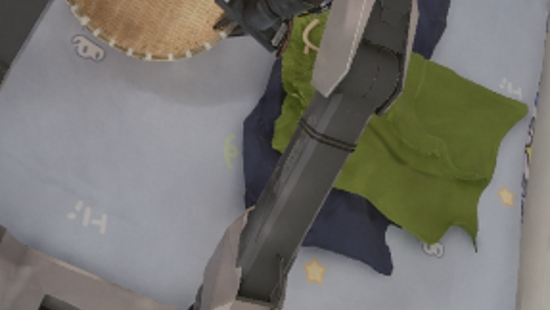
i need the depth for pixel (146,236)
1.113 m.
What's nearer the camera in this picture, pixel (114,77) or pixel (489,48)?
Pixel (114,77).
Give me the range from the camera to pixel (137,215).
1.120 m.
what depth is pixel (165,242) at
1.122 m.
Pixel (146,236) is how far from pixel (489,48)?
0.814 m.
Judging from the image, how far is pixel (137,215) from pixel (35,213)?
0.134 m.
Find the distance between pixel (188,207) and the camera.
1.160 m.
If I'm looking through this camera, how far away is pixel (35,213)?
1.055 m.
